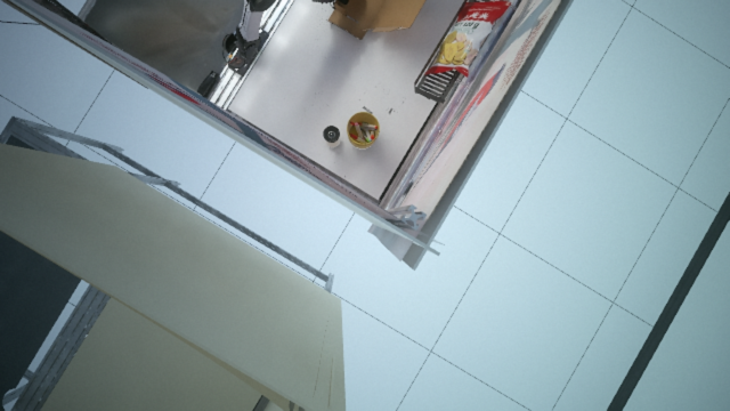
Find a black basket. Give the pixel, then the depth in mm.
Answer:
[416, 88], 1328 mm

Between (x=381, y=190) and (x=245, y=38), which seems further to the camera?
(x=381, y=190)

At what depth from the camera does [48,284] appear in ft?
5.340

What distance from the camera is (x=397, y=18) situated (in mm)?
1580

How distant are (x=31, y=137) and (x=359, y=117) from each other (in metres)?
1.269

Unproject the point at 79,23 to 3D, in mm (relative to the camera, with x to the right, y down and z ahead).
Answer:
(-785, -500, 1160)

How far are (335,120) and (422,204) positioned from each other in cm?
85.7

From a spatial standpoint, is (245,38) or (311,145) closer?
(245,38)

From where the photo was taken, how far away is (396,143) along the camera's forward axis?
1694mm

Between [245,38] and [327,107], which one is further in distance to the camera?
[327,107]

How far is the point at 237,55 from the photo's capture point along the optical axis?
1.660m

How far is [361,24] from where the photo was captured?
169.4 cm

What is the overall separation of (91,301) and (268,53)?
1190mm

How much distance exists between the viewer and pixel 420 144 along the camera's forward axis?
171.9 centimetres

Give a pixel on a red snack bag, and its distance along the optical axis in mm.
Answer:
[469,39], 1271 mm

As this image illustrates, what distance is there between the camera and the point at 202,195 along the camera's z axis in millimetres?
2424

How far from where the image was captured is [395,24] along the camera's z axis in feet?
5.165

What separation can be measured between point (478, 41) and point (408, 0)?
0.458 metres

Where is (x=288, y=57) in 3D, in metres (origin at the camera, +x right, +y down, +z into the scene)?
(-0.307, -0.589, 1.681)
